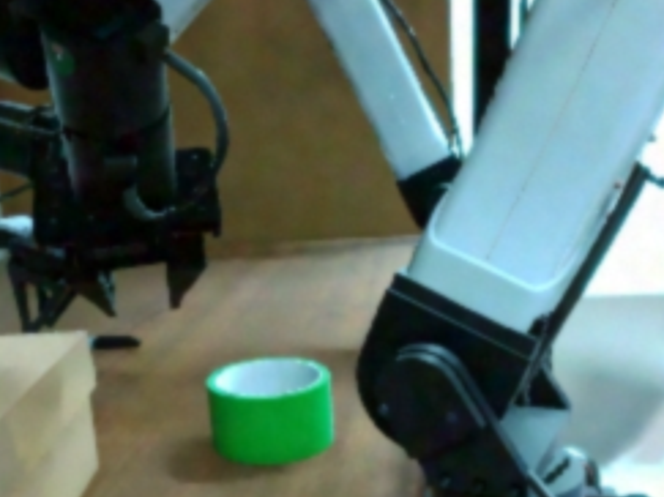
What distance is point <61, 17> from the camera at?
Answer:
Approx. 399 millimeters
Guess how far the green tape roll near <258, 405> is from the lens.
Answer:
Approx. 591 millimeters
For this image, is the camera closer to point <654, 72> or not, when compared with point <154, 274>? (yes/no)
Answer:
Yes
Which is the far one, point <607, 159> or point <86, 282>?
Answer:
Point <86, 282>
Can you tell me which is farther away, point <260, 446> or point <45, 228>?
Answer:
Point <260, 446>
